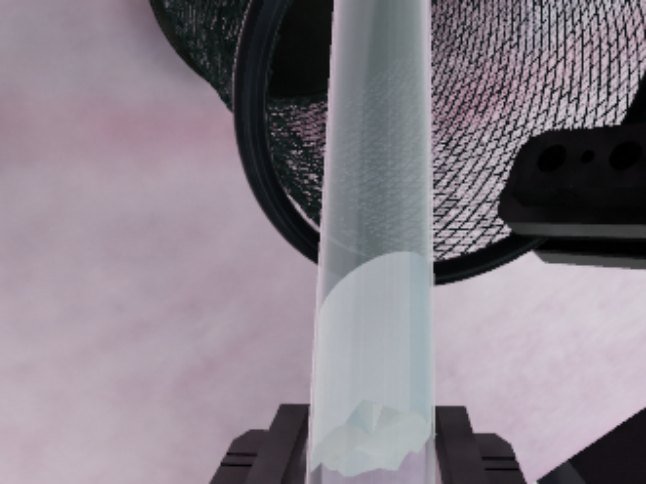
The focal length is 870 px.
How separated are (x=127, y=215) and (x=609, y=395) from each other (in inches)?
10.14

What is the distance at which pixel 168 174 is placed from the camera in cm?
25.9

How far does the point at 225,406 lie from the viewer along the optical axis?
0.319m

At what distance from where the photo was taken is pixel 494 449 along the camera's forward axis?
140mm

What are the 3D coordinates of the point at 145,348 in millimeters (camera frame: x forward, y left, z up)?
(291, 59, -36)

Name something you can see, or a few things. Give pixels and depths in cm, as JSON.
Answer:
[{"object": "slender cylinder", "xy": [356, 443], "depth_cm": 12.7}, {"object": "black mesh holder", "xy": [244, 38], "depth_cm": 14.0}]

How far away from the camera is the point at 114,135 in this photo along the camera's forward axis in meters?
0.247

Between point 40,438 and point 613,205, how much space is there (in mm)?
212

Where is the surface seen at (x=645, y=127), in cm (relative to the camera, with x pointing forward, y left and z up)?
(16.3, -6.1, 2.1)

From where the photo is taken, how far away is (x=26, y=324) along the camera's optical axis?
269 mm

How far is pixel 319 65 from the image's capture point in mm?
251

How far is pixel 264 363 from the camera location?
314mm

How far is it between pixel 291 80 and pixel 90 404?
130 mm

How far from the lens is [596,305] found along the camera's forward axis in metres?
0.366
